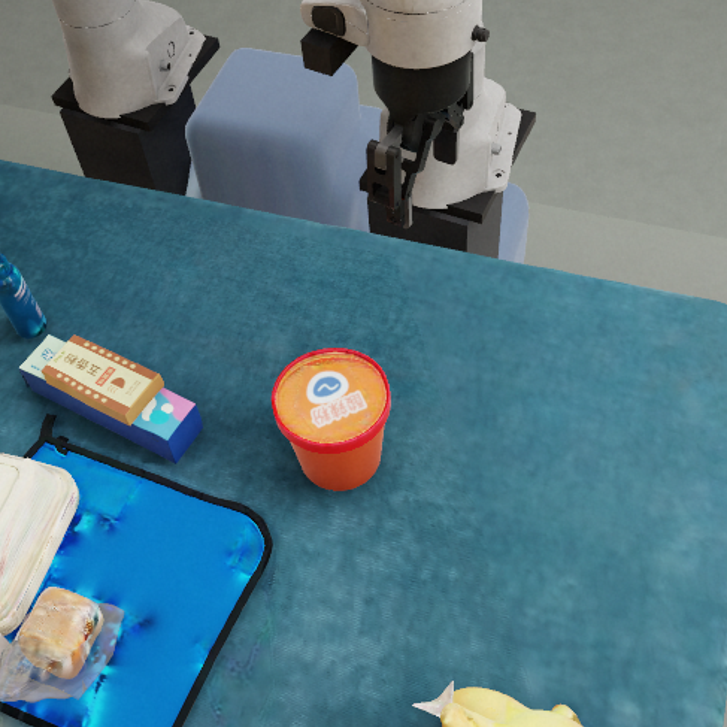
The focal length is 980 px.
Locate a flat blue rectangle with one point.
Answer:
(154, 671)

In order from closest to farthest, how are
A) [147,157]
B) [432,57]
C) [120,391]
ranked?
[432,57]
[120,391]
[147,157]

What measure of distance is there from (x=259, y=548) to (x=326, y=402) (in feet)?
0.56

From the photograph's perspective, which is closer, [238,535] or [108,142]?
[238,535]

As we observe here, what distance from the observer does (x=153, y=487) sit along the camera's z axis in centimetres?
105.2

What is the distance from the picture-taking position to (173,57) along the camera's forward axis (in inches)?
56.61

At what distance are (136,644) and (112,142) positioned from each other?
0.79 m

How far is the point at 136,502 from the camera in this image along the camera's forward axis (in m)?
1.04

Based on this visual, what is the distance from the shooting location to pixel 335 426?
0.95 m

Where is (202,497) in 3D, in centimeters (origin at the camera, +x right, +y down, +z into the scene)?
(-17.1, 14.3, 103.9)

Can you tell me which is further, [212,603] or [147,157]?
[147,157]

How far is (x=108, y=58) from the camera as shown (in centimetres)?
133.6

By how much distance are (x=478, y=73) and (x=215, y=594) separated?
25.51 inches

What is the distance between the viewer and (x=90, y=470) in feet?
3.50

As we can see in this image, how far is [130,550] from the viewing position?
1010 millimetres

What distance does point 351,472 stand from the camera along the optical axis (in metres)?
1.00

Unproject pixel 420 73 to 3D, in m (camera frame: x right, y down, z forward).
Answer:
(0.041, -0.210, 0.717)

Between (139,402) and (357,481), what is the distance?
9.72 inches
